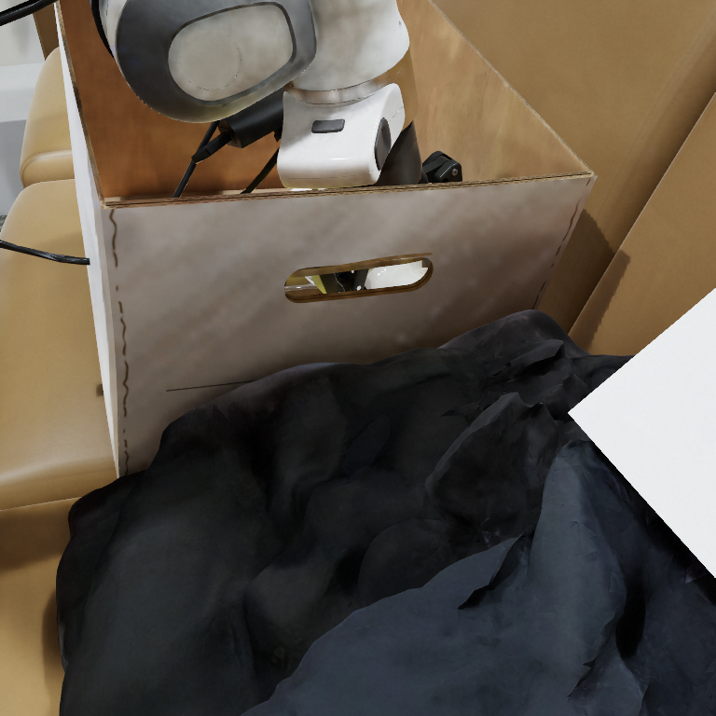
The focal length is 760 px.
farther from camera: the surface at (284, 208) than the surface at (113, 388)?
No
Need depth of the surface at (598, 484) from the camera. Tell me briefly.
Relative to the camera, the surface at (598, 484) sits at a depth of 335 mm.
Length of the straight line joining the surface at (598, 484) and the surface at (113, 388)? Tell me briefly.
The surface at (598, 484) and the surface at (113, 388) sit about 328 mm from each other.
How much farther from the viewer is the surface at (616, 337) than the surface at (299, 598)? Tell me briefly.
The extra depth of the surface at (616, 337) over the surface at (299, 598) is 179 mm.
If I'm looking through this camera, how far away is the surface at (340, 144)? Tell me briefly.
The depth of the surface at (340, 144) is 467 mm.
